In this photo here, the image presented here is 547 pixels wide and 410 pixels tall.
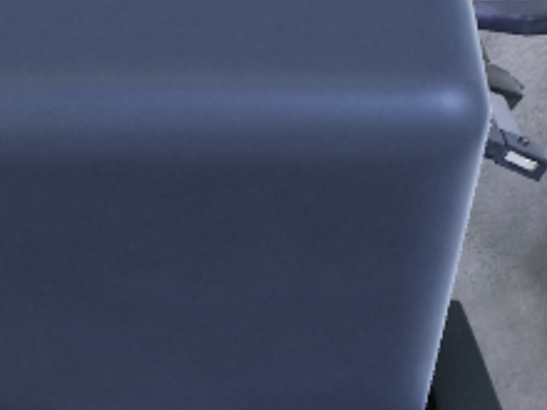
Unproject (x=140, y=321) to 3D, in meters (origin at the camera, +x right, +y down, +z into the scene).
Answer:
(-0.013, 0.011, 0.128)

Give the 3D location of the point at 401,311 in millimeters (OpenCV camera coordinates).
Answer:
(12, 10, 127)

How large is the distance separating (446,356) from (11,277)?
5.4cm

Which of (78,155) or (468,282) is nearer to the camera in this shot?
(78,155)

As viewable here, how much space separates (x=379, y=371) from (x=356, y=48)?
0.039m

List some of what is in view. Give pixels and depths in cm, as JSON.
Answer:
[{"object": "dark rectangular box", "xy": [68, 145], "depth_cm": 10.8}]

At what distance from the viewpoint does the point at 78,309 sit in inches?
4.96

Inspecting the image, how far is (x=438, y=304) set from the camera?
0.422ft

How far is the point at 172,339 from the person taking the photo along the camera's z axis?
0.130 m

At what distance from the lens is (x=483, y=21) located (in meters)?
0.732

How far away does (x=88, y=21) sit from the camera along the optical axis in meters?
0.111

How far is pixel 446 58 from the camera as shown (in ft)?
0.361

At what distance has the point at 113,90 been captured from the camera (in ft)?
0.351

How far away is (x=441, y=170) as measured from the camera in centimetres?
11.1

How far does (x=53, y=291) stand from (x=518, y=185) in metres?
1.686

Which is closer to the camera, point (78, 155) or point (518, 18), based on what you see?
point (78, 155)
